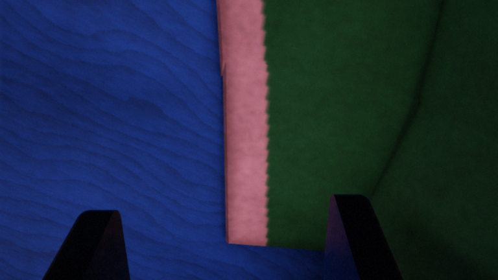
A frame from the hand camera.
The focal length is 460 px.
Q1. side-to-side offset of point (458, 201) from fingertips
Use mm. Positive means right.
A1. 67

Q2. How much do the fingers need to go left or right to get in line with point (52, 164), in mm? Use signs: + is right.
A2. -69

Q3. With depth held fixed, what translation aligns the gripper with point (494, 23), in mm? Count right and down as positive.
A3. 71, -28

Q4. How much further along its pointing direction must the tool tip go to reach the level of point (494, 23), in mm?
A4. 56

